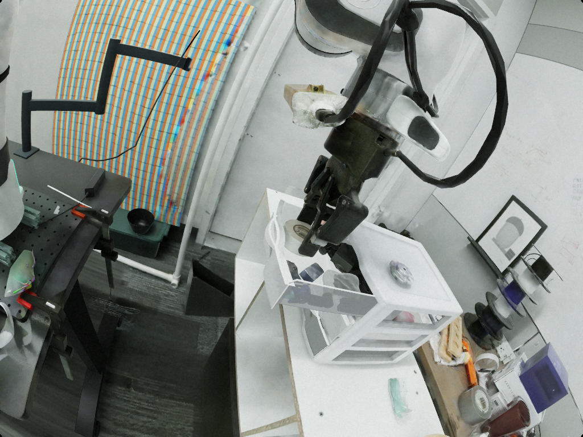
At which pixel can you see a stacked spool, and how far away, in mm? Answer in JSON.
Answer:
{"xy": [490, 318], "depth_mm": 690}

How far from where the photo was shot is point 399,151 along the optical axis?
0.198 meters

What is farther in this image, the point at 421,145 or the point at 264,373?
the point at 264,373

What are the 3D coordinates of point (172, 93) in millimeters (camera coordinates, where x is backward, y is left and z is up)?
(-951, 544, 570)

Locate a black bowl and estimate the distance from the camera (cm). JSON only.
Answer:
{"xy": [145, 218], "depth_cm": 120.7}

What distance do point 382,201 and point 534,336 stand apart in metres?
1.150

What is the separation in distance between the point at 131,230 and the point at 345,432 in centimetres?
130.2

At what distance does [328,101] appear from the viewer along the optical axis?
0.545ft

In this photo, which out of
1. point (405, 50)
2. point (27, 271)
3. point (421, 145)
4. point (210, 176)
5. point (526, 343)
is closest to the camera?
point (405, 50)

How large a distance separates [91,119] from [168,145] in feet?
1.534

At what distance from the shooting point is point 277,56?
38.60 inches

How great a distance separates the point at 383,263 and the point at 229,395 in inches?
20.92

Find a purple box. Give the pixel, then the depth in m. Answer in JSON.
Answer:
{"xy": [534, 363], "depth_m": 0.374}

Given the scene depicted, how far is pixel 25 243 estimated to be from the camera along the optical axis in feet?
0.873

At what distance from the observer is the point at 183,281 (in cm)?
129.3

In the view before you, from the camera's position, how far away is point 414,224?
5.134 ft

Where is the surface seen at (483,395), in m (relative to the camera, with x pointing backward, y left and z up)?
(-0.427, -0.538, -0.497)

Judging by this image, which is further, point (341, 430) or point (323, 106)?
point (341, 430)

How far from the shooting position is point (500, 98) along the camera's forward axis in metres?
0.064

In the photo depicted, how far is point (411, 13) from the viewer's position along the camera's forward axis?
0.099 m
